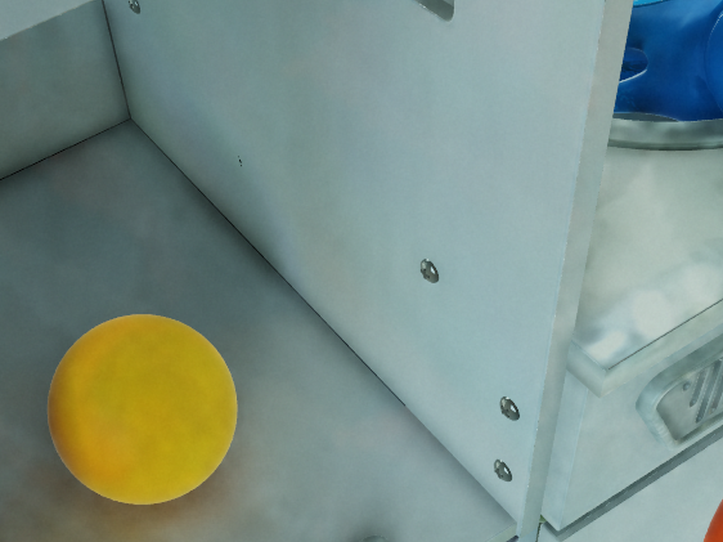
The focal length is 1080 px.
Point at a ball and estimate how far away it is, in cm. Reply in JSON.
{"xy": [135, 444], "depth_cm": 33.1}
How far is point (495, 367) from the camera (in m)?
0.313
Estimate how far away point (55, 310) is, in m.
0.441
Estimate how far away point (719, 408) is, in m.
0.344
